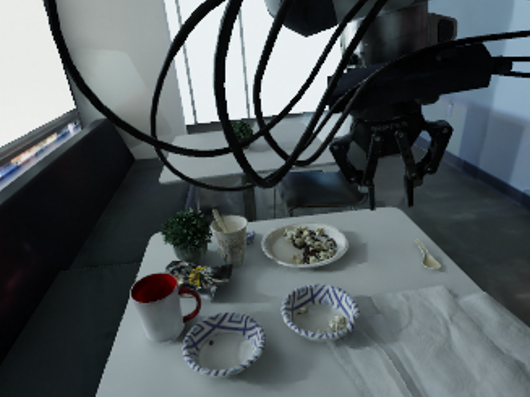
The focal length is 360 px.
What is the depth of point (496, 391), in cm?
55.2
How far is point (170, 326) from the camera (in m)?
0.690
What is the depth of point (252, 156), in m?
1.663
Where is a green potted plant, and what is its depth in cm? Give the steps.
Pixel: (183, 243)
Edges: (172, 217), (206, 251)
Size in pixels = √((206 - 172)² + (251 - 217)²) = 48 px
True size ≈ 12.2 cm
Depth = focal length · true size / size in pixels = 360 · 12.2 / 48 = 91.5 cm
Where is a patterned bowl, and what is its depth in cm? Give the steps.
Pixel: (328, 302)
Edges: (282, 312), (359, 312)
Size in pixels = 359 - 282 = 77 px
True size ≈ 14.5 cm
Depth = focal length · true size / size in pixels = 360 · 14.5 / 77 = 67.8 cm
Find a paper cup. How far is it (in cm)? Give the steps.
Pixel: (235, 250)
Edges: (229, 215), (229, 264)
Size in pixels = 264 - 215 = 49 px
True size ≈ 12.2 cm
Depth = focal length · true size / size in pixels = 360 · 12.2 / 49 = 89.6 cm
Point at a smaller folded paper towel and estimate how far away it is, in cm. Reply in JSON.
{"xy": [423, 326], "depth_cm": 67.8}
